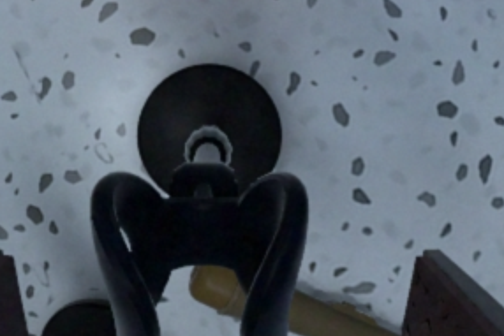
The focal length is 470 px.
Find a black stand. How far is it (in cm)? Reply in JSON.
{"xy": [205, 139], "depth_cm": 22.3}
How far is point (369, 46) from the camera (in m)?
0.358
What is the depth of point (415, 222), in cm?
38.4
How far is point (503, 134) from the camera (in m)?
0.370
